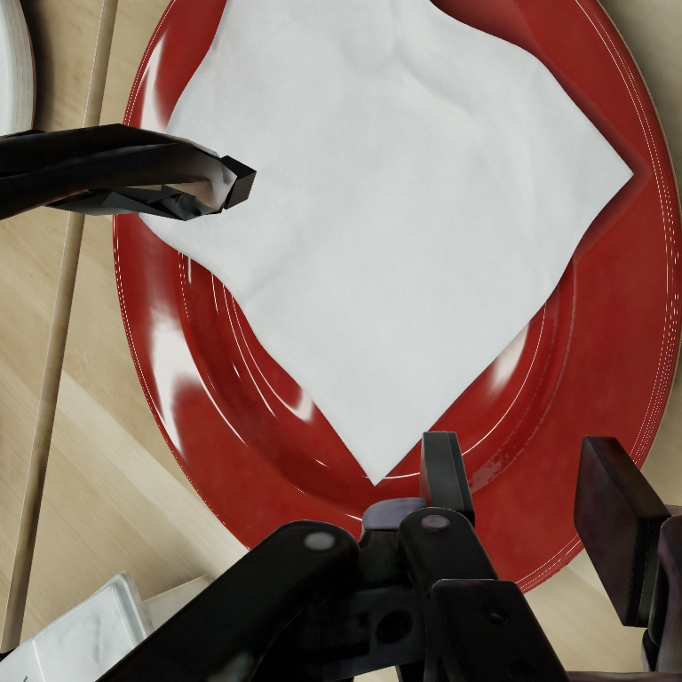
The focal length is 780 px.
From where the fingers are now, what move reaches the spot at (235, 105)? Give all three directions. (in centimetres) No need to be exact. left: 9, up: 8 and forward: 18
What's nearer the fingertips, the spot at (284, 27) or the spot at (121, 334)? spot at (284, 27)
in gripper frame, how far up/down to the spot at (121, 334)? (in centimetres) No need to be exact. down: 4
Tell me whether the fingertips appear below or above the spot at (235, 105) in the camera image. below
